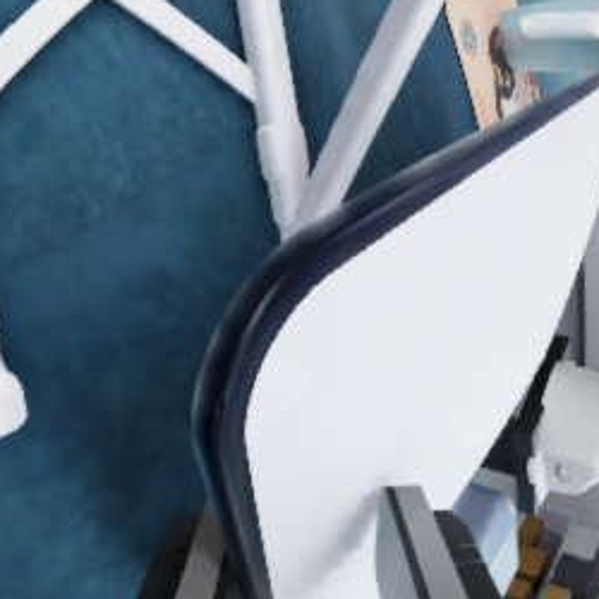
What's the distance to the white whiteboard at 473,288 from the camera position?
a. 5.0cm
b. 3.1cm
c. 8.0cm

c.

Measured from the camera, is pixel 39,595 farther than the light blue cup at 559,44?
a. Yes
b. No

b.

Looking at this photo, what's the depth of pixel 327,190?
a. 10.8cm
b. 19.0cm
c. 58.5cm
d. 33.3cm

b.

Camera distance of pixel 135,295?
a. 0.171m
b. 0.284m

a.

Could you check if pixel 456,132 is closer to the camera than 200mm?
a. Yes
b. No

b.

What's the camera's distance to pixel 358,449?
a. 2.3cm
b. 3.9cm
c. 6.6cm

c.

